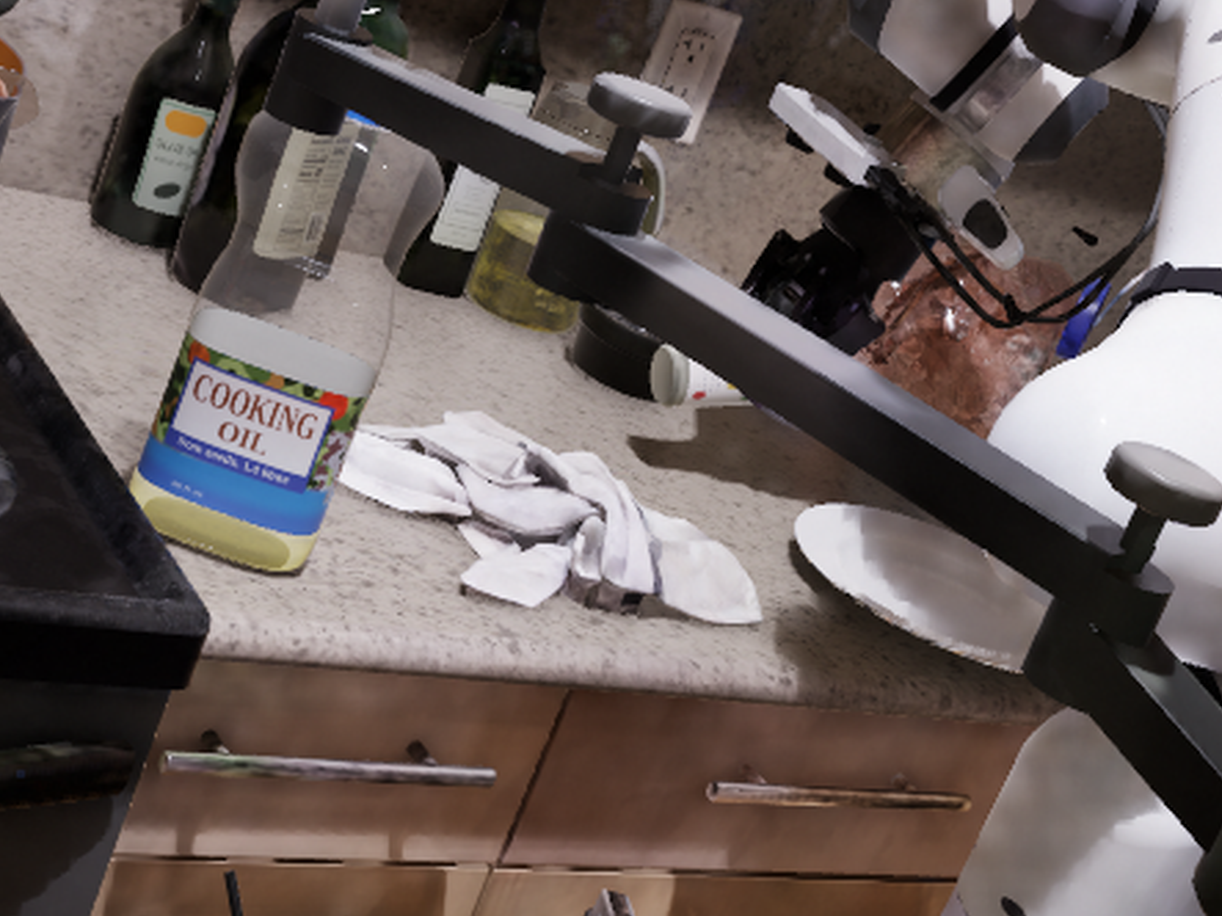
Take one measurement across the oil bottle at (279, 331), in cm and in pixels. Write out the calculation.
Physical size ≈ 10.1 cm
Endpoints: (195, 300), (380, 368)
Size in pixels = √((380 − 195)² + (368 − 300)²) = 197 px
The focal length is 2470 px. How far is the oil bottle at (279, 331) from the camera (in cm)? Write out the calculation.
Depth = focal length × physical size ÷ size in pixels = 2470 × 10.1 ÷ 197 = 126.6 cm
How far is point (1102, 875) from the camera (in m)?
0.99
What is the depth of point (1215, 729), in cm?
59.5
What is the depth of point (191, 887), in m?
1.36
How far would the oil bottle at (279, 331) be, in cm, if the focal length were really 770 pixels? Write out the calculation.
Depth = focal length × physical size ÷ size in pixels = 770 × 10.1 ÷ 197 = 39.5 cm
